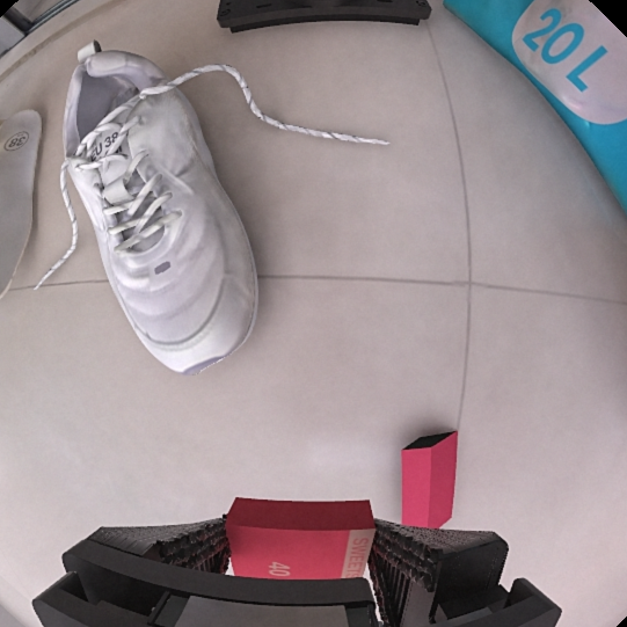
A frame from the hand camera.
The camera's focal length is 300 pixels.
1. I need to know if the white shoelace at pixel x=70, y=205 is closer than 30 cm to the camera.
yes
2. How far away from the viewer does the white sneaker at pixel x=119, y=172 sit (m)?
0.130 m
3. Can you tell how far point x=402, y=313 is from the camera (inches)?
7.4 in
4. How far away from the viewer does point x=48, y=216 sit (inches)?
8.0 in
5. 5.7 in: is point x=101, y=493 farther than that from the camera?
yes
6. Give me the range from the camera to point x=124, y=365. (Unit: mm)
199 mm
